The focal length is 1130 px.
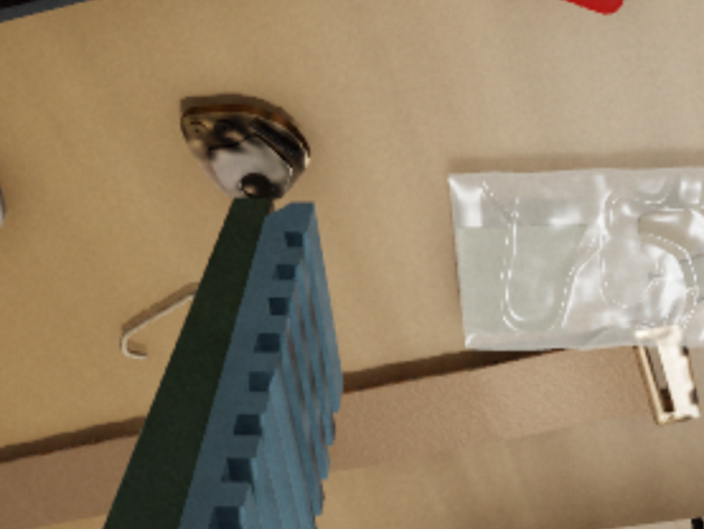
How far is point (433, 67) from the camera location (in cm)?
18.2

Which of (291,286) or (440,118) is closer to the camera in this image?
(291,286)

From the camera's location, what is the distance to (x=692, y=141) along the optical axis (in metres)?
0.185

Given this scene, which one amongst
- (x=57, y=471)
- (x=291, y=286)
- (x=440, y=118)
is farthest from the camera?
(x=57, y=471)

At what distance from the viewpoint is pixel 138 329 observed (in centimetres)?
23.0

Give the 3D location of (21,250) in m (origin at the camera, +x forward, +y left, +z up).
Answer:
(0.221, 0.060, 0.003)

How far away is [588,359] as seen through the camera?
0.723ft

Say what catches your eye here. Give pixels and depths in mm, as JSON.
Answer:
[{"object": "small metallic component", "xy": [240, 164], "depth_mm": 195}, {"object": "small clear zip bag", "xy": [545, 278], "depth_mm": 201}, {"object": "watch component", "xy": [687, 410], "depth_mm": 225}]

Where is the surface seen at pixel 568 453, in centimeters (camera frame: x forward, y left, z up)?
(24.5, -4.7, -4.1)

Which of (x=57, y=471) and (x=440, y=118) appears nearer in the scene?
(x=440, y=118)

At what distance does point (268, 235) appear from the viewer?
0.099m

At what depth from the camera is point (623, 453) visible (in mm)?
243

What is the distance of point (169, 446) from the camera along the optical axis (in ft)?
0.273

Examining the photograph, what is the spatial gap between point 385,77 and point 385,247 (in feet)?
0.123

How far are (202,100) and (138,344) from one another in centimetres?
6.4

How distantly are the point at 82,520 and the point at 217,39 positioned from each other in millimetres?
142

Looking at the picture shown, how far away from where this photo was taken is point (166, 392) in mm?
87

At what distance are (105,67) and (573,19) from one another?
7.6cm
